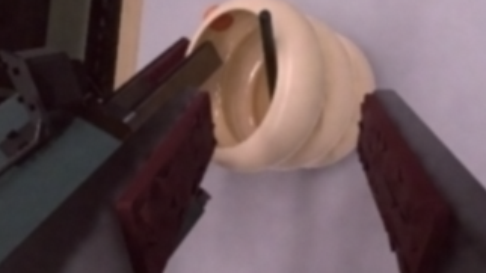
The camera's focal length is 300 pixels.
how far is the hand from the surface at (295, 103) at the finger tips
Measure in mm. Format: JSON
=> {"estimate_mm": 64}
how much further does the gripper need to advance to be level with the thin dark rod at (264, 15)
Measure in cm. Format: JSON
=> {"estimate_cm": 5.6}
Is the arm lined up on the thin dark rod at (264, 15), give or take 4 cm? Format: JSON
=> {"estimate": true}
